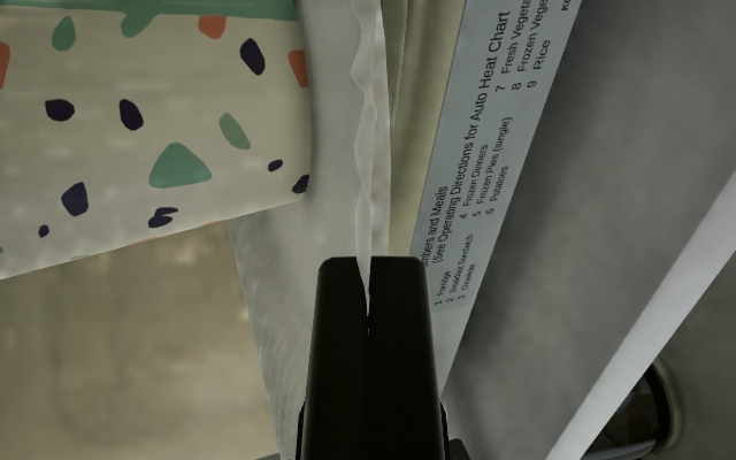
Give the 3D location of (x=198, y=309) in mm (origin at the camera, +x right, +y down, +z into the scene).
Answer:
(-79, 37, 316)

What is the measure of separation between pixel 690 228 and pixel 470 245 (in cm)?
6.5

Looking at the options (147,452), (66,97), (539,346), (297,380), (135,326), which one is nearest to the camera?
(66,97)

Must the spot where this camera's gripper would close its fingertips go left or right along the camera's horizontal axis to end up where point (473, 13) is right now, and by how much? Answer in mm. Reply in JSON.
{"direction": "right", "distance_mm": 22}

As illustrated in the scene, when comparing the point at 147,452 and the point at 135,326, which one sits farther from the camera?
the point at 135,326

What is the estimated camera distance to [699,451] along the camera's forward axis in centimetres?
90.8

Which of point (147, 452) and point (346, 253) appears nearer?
point (346, 253)

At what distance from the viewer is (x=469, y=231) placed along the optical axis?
19.8cm

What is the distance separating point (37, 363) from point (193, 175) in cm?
17.7

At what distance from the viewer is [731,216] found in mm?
154

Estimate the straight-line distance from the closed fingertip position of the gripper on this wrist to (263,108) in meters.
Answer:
0.077

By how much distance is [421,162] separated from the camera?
17.5 cm

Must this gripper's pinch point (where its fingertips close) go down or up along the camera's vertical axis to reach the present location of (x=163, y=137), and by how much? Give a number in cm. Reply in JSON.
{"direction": "up", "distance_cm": 3.0}

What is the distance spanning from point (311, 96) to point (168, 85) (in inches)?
1.20

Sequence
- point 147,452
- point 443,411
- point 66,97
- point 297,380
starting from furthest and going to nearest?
point 147,452 → point 297,380 → point 66,97 → point 443,411

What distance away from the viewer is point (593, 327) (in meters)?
0.197

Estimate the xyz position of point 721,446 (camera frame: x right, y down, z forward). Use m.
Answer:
(0.450, 0.276, 0.868)

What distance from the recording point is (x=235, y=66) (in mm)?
142

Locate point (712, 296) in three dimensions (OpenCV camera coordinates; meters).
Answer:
(0.424, 0.081, 0.838)

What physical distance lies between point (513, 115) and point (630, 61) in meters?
0.030

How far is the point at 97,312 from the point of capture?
1.008 feet

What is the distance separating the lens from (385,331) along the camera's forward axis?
0.063 metres

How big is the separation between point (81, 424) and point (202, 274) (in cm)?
9.1

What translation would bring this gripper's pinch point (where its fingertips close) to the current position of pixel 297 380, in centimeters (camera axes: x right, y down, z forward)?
(-1.9, 2.9, 10.2)

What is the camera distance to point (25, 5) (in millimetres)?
129

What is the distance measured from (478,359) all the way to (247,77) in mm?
172

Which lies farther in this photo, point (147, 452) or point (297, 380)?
point (147, 452)
